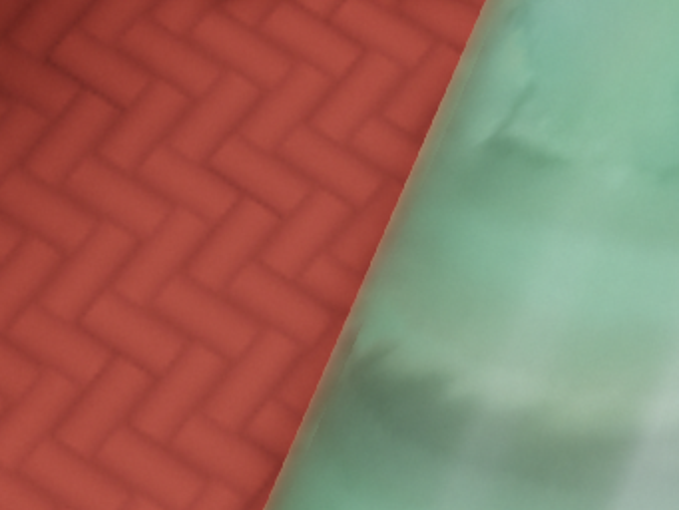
How much more distant from the viewpoint is the spot at (18, 483) than the spot at (532, 222)? (Unit: centimeters) Round it. Spell it out.

Eight centimetres

What's the length of the vector from the spot at (482, 489) to the spot at (237, 6)? (Unit: centimeters) Round it. Spell it out.

Fourteen centimetres

What's the 3D distance the spot at (114, 305) to the spot at (353, 30)? (Unit: centimeters) Round it. Spell it out.

Five centimetres

What's the depth to the spot at (482, 489)? (Unit: centimeters) Round it. Spell it out.

Fifty centimetres

Depth of the spot at (237, 6) from the viewer? (Unit: centimeters) Round it. Spell it out.

Sixty-two centimetres

How much distance separates the camera from the spot at (353, 30)? (Unit: centimeters) Round it. Spell it out.

Sixty-two centimetres

Is the spot at (114, 305) less than 30 centimetres away from where the picture was taken? True or false?

False

